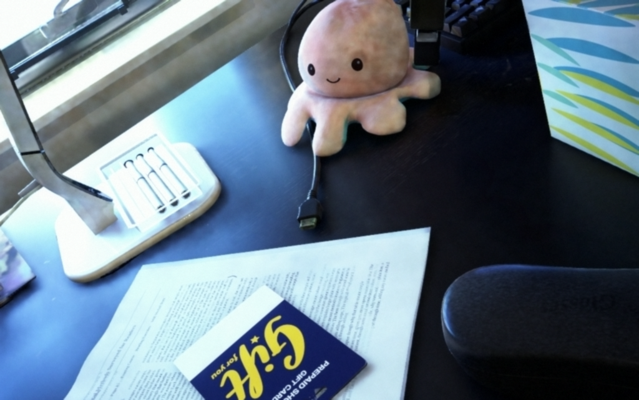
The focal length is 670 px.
The camera's distance to point (613, 290) comes out to 14 inches.
Of point (527, 81) and the gift card located at (296, 346), the more remote from the camera is point (527, 81).
A string stretched from the desk lamp located at (88, 222) to the gift card located at (296, 346) would measure 13 inches.
Comparing point (281, 315) with the desk lamp located at (88, 222), the nearer to the camera is point (281, 315).
The camera is separated from point (389, 340) by 18 inches.
Measured from the camera, point (171, 120) sits behind the cable located at (307, 217) by 12 inches.
Point (488, 42) appears at a camera distance of 28 inches.
